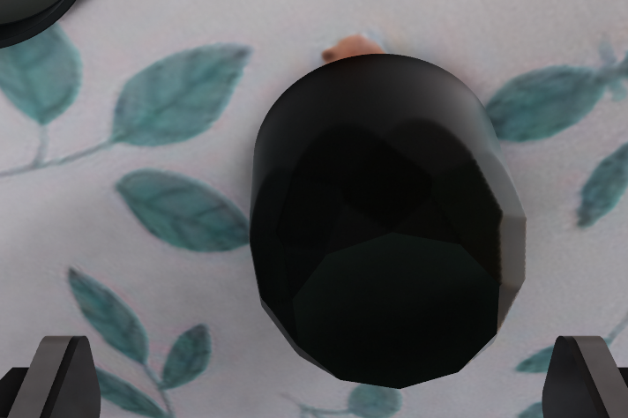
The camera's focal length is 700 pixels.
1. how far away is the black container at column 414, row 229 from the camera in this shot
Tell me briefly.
153 mm or so.
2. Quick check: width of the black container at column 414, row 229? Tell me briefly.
roughly 68 mm
